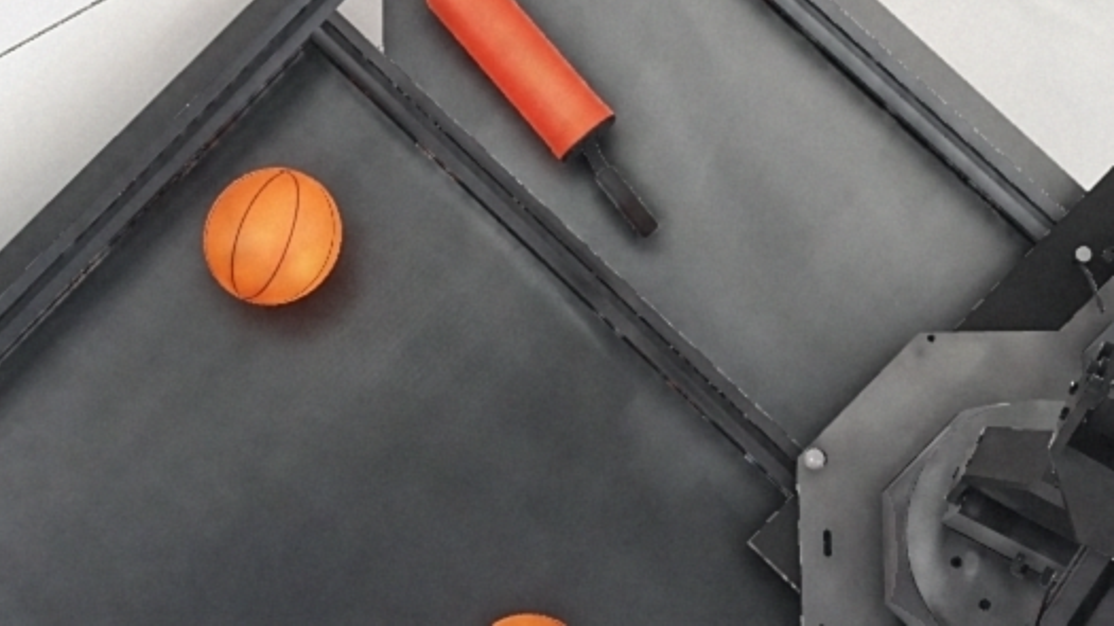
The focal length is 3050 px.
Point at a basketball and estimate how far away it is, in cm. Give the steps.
Pixel: (279, 262)
Endpoints: (204, 235), (341, 235)
Span in pixels = 341 - 204 = 137 px
Real span ≈ 6.6 cm
Distance = focal length × real span / span in pixels = 3050 × 6.6 / 137 = 146.9 cm
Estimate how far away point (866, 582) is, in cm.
143.7
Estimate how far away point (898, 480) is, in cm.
141.0
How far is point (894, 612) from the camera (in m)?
1.432
